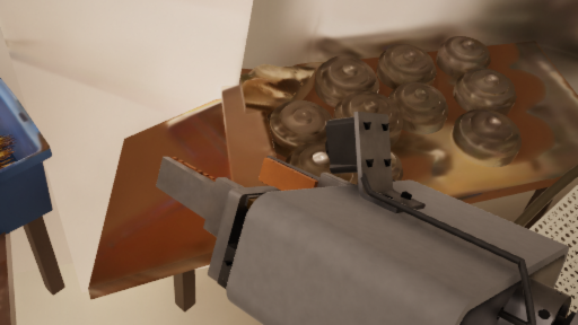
The distance between the camera and the point at x=429, y=304 comes out to 6.7 inches.
The distance between the camera and the point at x=440, y=323 comes out to 6.6 inches.
The distance between the camera and the point at x=412, y=230 comes out to 8.6 inches.
The distance between the camera and the point at x=340, y=123 comes out to 10.0 inches.
The distance between the camera and the point at x=374, y=143 comes out to 10.0 inches.
The distance between the camera and the point at x=253, y=247 comes out to 8.2 inches.
In the real scene, the point at x=253, y=247 and the point at x=410, y=287 are separated by 2.4 inches, point to point.
Measured point to point, the point at x=412, y=230 and the point at x=440, y=323 are 2.2 inches apart.
